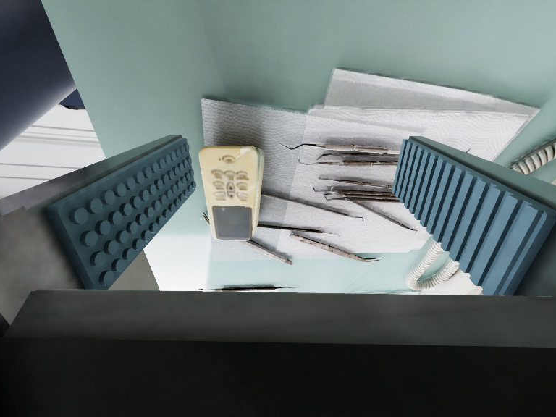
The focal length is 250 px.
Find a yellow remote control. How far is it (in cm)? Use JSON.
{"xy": [227, 183], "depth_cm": 21.6}
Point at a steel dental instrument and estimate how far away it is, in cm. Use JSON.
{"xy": [365, 163], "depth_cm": 24.1}
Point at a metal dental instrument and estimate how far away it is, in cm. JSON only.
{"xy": [294, 202], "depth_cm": 27.2}
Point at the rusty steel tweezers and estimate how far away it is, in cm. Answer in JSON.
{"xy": [351, 255], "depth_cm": 36.6}
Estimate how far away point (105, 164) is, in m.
0.061
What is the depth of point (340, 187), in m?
0.269
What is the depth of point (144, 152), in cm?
7.2
